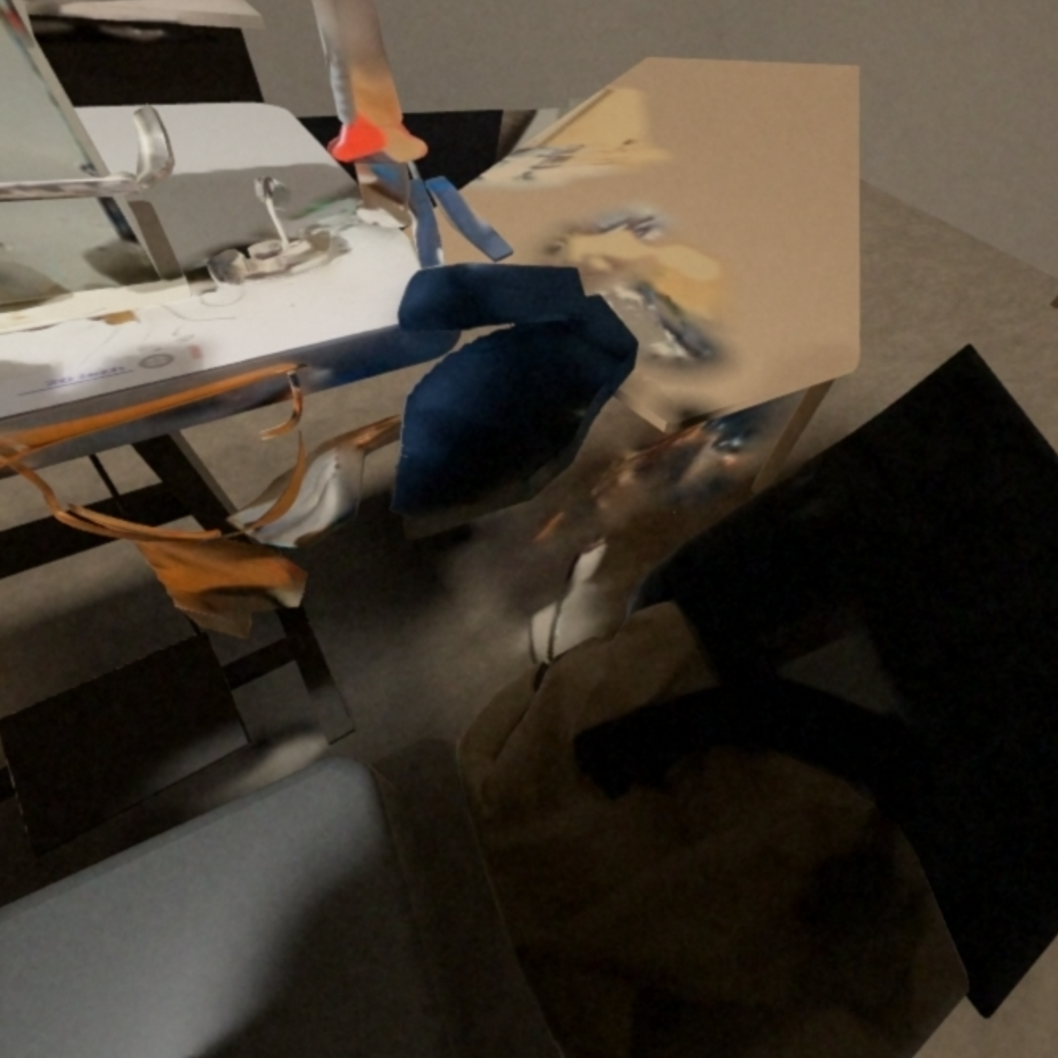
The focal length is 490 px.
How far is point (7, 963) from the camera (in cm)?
50.0
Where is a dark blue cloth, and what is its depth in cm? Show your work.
Pixel: (566, 366)
Edges: (510, 506), (520, 265)
Apparent span = sqrt((520 - 510)^2 + (506 - 265)^2) = 241 px
Physical span: about 21.9 cm
Distance = focal length * physical span / apparent span = 490 * 21.9 / 241 = 44.5 cm
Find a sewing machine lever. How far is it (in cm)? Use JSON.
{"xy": [148, 137], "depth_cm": 32.1}
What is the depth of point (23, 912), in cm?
52.3
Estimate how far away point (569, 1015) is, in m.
0.537
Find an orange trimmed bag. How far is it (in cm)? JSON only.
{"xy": [210, 590], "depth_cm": 41.6}
